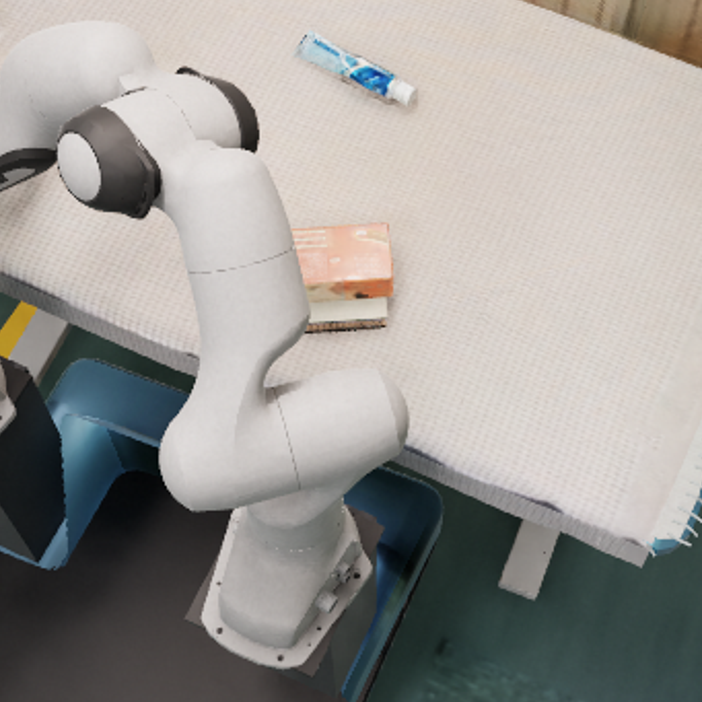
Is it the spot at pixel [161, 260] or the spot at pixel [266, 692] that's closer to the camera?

the spot at pixel [161, 260]

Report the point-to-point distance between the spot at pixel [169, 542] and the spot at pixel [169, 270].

0.64 m

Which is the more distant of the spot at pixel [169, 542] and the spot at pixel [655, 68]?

the spot at pixel [169, 542]

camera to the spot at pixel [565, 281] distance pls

1.93 m

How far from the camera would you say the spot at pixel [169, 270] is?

1.94 m

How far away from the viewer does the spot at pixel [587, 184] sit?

2.00 m

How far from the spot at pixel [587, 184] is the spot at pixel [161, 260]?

0.60 m

